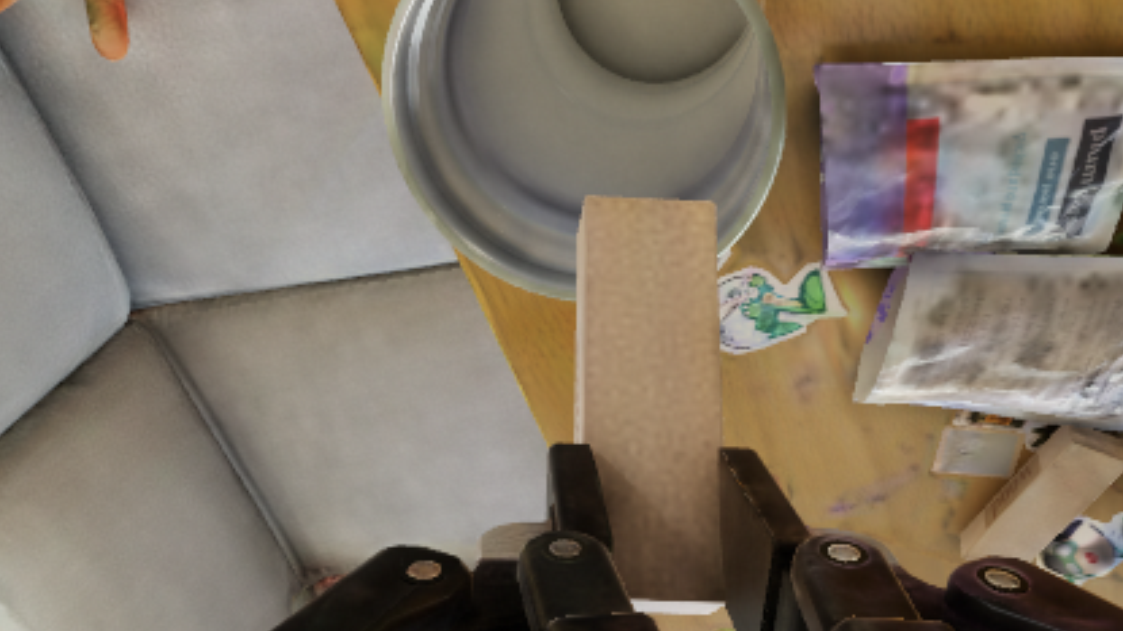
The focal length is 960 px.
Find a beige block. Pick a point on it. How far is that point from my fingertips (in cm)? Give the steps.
Where the fingertips would meet: pixel (645, 497), depth ~ 17.1 cm
Beige block: pixel (667, 456), depth ~ 16.4 cm
Forward = object depth - fingertip depth = 16.4 - 17.1 = -0.7 cm
Right of the fingertips ~ 0.3 cm
Down from the fingertips ~ -0.7 cm
Total distance = sqrt(forward**2 + right**2 + down**2) = sqrt((-0.7)**2 + 0.3**2 + (-0.7)**2) = 1.0 cm
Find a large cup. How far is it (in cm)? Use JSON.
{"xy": [677, 96], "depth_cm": 32.5}
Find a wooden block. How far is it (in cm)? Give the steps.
Pixel: (1072, 464)
Edges: (1017, 474), (1068, 525)
Size in pixels = sqrt((1068 - 1017)**2 + (525 - 474)**2) = 72 px
True size ~ 2.9 cm
Distance = focal length * true size / size in pixels = 960 * 2.9 / 72 = 38.7 cm
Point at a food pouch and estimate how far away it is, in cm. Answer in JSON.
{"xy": [975, 128], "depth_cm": 30.0}
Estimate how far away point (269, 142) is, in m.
1.051
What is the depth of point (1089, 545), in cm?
42.1
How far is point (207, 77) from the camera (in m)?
1.013
